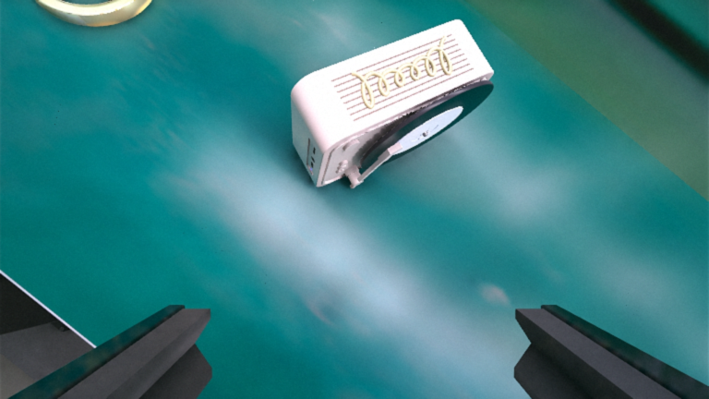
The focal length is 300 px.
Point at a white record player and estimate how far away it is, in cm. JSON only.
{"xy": [391, 114], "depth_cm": 16.3}
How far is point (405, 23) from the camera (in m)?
0.299
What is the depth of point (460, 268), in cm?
25.6
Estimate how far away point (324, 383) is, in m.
0.218
